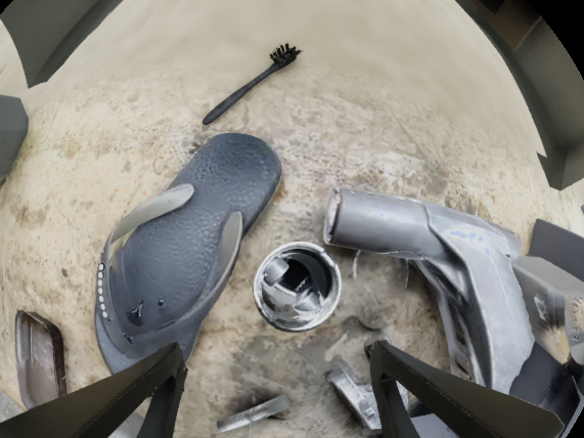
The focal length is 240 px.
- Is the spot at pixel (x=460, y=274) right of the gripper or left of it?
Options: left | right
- right
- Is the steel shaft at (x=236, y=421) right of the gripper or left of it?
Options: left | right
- left
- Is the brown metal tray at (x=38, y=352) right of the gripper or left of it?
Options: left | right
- left
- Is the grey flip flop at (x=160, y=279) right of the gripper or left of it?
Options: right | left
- left
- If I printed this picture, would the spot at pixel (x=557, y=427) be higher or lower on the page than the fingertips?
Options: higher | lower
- lower
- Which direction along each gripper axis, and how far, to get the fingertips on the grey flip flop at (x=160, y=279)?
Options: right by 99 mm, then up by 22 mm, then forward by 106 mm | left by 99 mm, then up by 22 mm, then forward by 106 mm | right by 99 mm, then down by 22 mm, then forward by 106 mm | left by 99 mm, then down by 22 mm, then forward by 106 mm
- left by 99 mm, then down by 22 mm, then forward by 106 mm
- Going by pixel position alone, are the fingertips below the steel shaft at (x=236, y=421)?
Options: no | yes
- no
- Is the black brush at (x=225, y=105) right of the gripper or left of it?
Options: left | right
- left
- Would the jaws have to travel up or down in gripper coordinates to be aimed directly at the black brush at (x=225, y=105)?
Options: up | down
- up
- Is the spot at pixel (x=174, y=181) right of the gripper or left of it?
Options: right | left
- left
